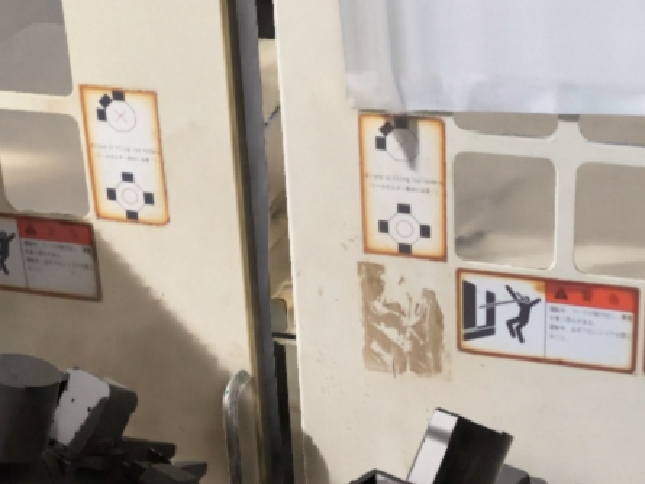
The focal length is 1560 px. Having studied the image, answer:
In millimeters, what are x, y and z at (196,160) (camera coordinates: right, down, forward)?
(-99, -64, 1246)

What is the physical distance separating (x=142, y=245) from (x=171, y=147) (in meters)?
0.10

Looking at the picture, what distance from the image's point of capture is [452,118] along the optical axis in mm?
1155

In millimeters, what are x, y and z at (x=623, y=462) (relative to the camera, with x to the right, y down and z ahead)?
(241, 176, 1230)

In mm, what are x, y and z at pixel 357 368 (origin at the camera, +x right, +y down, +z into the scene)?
(29, 104, 1279)

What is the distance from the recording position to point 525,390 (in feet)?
4.04

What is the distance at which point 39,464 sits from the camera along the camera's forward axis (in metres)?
1.15

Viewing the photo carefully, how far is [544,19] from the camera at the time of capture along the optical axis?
3.595 ft

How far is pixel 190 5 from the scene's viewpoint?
1190mm

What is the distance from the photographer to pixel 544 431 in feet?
4.08

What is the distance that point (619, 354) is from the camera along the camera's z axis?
119.0 cm

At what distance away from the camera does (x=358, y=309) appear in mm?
1254

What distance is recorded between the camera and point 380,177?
1.20 metres
